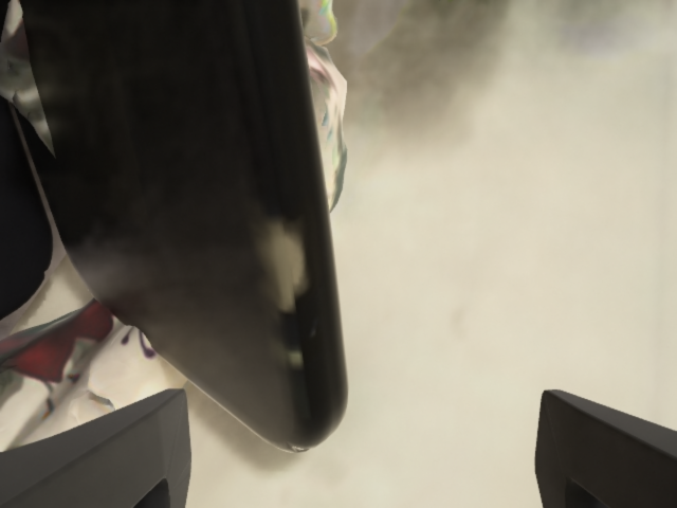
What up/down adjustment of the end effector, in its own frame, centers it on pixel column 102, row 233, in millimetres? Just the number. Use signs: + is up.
-12
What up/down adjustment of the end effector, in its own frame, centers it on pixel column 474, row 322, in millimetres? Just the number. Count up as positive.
-37
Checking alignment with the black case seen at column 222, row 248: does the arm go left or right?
left
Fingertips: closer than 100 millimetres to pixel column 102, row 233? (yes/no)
No.
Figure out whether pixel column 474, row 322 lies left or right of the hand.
right
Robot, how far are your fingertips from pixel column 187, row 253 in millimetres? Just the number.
96
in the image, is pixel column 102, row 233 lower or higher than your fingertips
Higher.
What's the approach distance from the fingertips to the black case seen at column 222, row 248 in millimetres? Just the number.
71
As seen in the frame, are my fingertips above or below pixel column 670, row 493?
Above.
